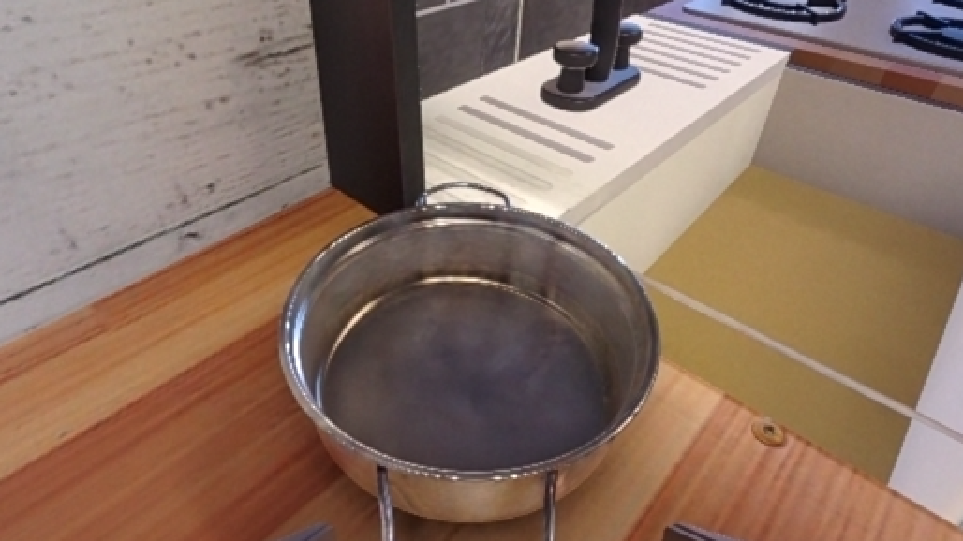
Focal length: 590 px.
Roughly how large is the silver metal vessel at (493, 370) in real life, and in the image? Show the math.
Actual span ≈ 9.1 cm
Edges: (337, 462), (642, 284)
Span in pixels = √((642 - 337)² + (462 - 284)²) = 353 px
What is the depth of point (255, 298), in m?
0.196
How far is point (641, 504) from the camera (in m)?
0.142
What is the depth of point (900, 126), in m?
0.384
